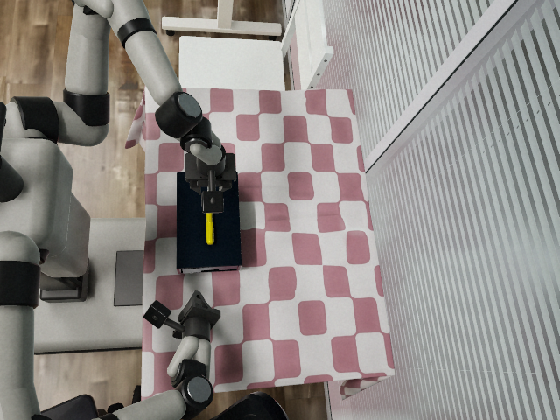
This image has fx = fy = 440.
Operator: Checking: how far is pixel (55, 207) from my camera right now? Answer in m.
Robot: 0.77 metres
Operator: Checking: how far is pixel (234, 4) from my camera right now? Answer in m.
Robot: 2.32 metres
Operator: Checking: how far is pixel (128, 210) from my camera right now? Answer in m.
Robot: 1.88 metres
Operator: Checking: how far is pixel (128, 123) from my camera right now? Answer in m.
Robot: 2.01 metres
Operator: Checking: how far is pixel (81, 345) from my camera right now? Answer in m.
Robot: 1.51 metres
Operator: Checking: how far is pixel (383, 327) from my camera right now? Answer in m.
Robot: 1.13 metres
Operator: Distance of pixel (84, 367) from the lens? Answer in m.
Robot: 1.67 metres
